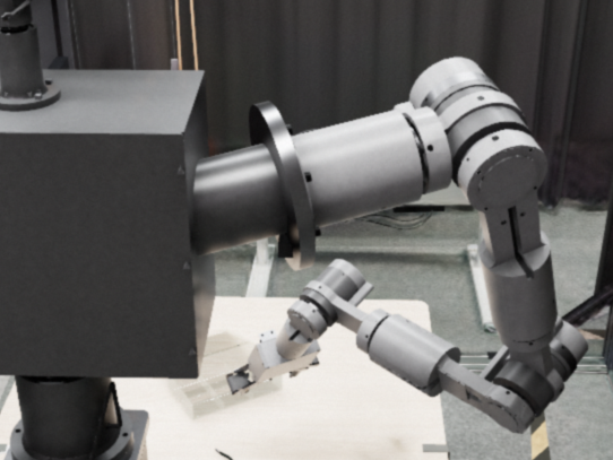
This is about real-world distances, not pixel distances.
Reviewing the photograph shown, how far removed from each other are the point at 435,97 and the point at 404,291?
7.924 ft

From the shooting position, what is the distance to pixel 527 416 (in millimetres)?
1239

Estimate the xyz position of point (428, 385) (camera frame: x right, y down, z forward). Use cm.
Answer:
(15.3, 19.6, 131.3)

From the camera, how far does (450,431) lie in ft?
9.20

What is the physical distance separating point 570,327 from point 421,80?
0.40 meters

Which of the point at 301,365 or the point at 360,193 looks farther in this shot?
the point at 301,365

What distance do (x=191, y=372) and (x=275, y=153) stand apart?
0.23 m

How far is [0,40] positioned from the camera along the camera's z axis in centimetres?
92.6

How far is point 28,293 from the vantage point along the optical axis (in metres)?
0.97

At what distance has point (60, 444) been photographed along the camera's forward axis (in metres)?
1.10

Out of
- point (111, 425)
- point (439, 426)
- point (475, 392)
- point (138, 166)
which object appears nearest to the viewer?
point (138, 166)

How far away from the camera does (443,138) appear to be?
1.01 m

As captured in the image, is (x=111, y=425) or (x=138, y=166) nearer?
(x=138, y=166)

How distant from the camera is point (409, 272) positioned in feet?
11.61

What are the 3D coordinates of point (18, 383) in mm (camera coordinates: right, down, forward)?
(-302, 161, 1086)

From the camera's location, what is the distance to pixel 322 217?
99.7 cm

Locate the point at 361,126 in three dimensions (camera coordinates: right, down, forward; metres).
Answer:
(0.053, -0.100, 1.006)

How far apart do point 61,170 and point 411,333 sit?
1.857 ft

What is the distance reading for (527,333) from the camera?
1.16 meters

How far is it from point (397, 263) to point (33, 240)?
270.8cm

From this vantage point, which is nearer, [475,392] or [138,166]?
[138,166]

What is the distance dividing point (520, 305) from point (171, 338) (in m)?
0.38

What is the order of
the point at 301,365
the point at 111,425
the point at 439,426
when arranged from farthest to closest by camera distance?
the point at 439,426 > the point at 301,365 > the point at 111,425
